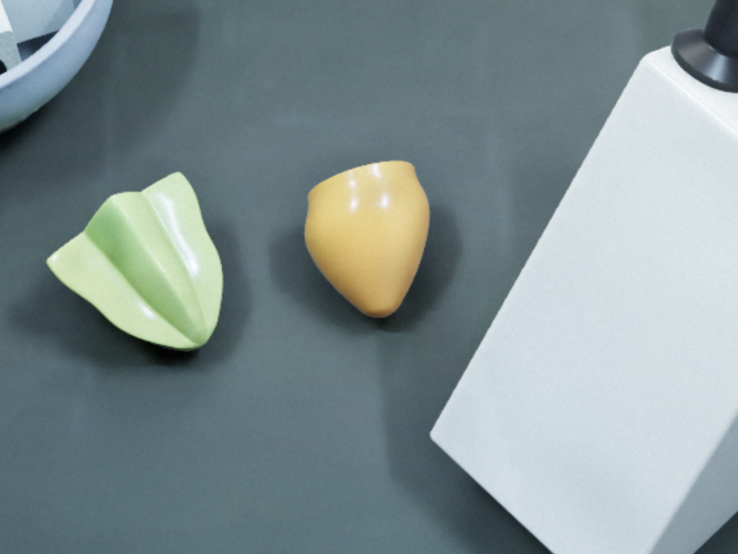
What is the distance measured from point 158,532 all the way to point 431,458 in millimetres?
82

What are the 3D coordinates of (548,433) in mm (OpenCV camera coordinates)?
(48, 42, 576)

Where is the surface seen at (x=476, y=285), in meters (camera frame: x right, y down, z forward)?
(0.033, 0.003, 0.655)

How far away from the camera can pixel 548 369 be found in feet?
1.873

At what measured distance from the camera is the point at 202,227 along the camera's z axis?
63.9 cm

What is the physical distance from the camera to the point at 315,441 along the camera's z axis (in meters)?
0.631

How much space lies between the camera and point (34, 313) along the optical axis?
0.657 metres

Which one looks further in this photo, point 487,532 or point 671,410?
point 487,532

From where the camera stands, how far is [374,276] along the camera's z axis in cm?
63.0

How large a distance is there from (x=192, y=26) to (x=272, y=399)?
0.139m

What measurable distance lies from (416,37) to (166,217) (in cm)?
11.6

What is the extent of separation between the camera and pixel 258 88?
27.29 inches

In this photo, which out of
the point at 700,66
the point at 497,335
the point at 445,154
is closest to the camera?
the point at 700,66

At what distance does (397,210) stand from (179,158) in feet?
0.289

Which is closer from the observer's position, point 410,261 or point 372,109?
point 410,261

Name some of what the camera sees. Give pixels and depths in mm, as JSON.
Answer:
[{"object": "toy carrot", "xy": [385, 231], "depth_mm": 628}, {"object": "toy knife block", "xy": [641, 286], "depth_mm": 545}]

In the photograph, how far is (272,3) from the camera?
0.709 metres

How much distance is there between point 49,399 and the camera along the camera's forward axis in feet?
2.106
